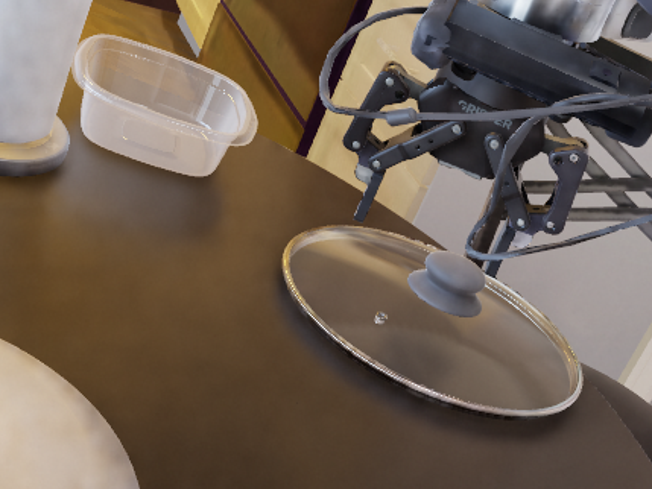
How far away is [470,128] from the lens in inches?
33.23

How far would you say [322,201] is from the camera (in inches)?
50.17

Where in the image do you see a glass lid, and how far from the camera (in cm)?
(415, 292), 109.5 cm

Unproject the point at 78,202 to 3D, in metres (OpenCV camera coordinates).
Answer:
(-0.201, -0.034, 1.077)

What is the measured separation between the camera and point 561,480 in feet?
3.248

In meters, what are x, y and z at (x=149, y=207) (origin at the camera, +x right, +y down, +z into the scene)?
(-0.148, -0.031, 1.120)

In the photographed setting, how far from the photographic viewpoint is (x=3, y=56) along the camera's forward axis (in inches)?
40.80

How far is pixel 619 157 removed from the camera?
1877 millimetres

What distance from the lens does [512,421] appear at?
1.040 metres

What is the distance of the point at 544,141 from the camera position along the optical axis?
0.846 metres

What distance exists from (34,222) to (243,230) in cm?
20.2

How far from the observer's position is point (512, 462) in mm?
985

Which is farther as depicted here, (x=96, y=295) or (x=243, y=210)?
(x=243, y=210)

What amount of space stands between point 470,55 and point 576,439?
1.400 feet

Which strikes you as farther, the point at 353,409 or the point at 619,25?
the point at 353,409

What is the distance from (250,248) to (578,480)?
32.9 centimetres

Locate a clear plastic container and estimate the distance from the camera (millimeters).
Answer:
(151, 88), 1296 millimeters

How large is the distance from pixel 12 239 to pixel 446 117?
43.7 cm

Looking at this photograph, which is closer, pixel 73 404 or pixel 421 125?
pixel 73 404
